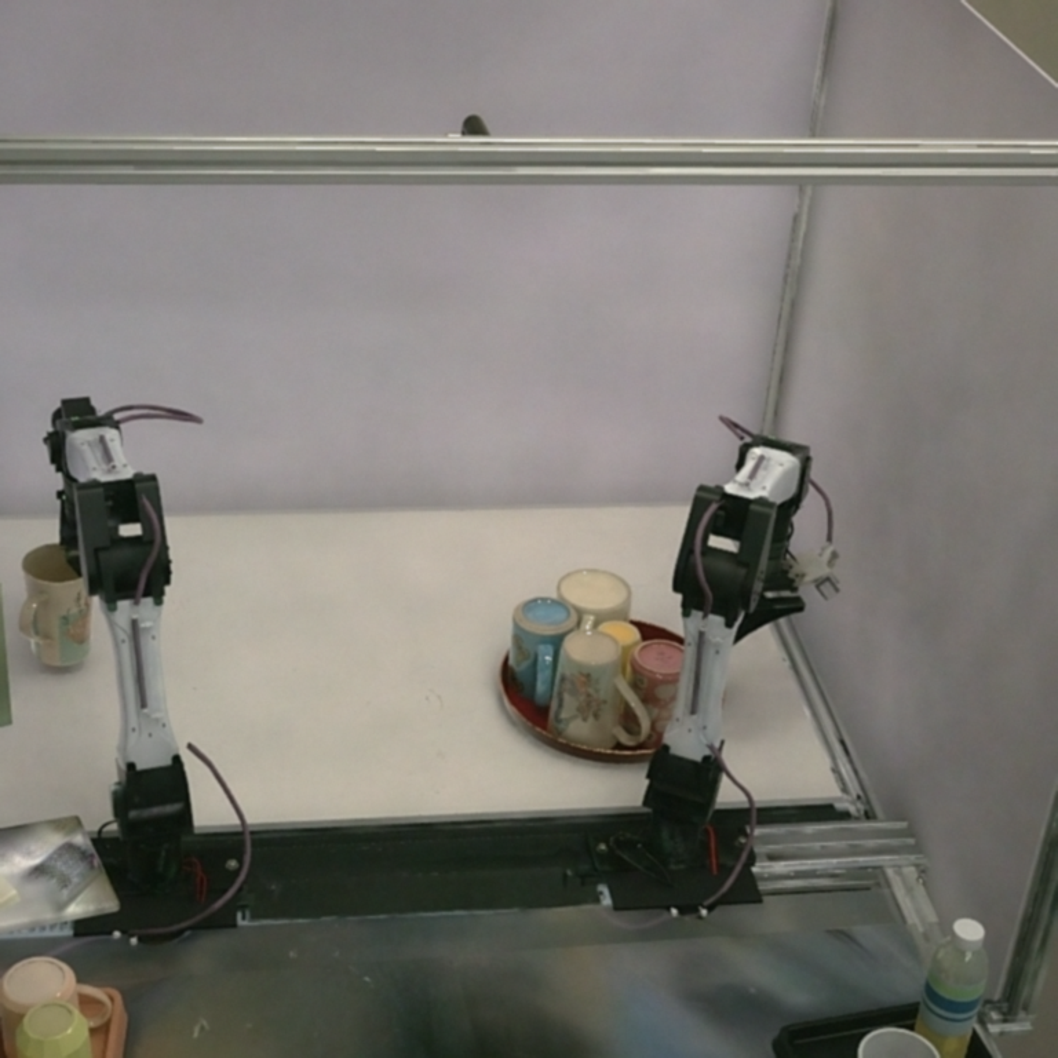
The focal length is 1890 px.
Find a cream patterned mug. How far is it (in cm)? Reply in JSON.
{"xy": [583, 701], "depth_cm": 238.2}
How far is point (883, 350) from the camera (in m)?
2.41
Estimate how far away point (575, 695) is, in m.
2.38
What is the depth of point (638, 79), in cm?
259.9
